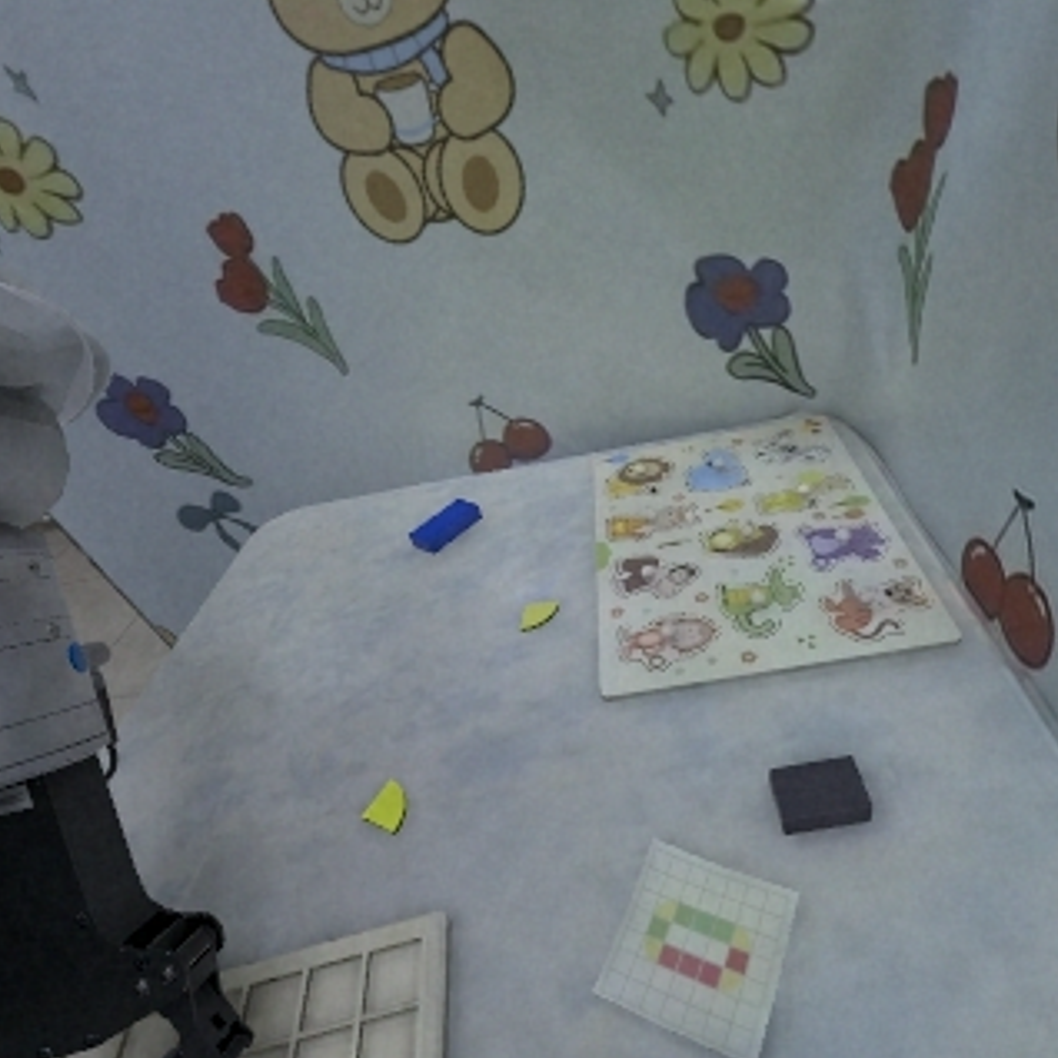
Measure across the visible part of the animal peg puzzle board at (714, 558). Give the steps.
Physical size ~ 22.6 cm
Endpoints: (596, 578), (897, 529)
Apparent size = sqrt((897 - 596)**2 + (578 - 529)**2) = 305 px
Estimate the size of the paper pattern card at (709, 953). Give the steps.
Physical size ~ 7.3 cm
Endpoints: (622, 919), (778, 980)
Apparent size = sqrt((778 - 622)**2 + (980 - 919)**2) = 168 px
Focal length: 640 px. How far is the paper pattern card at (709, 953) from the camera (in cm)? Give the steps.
Depth = focal length * physical size / apparent size = 640 * 7.3 / 168 = 27.8 cm
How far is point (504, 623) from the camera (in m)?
0.48
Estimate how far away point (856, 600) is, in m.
0.42
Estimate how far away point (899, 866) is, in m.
0.30
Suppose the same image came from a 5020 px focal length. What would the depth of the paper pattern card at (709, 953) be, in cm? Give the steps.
Depth = focal length * physical size / apparent size = 5020 * 7.3 / 168 = 218.1 cm
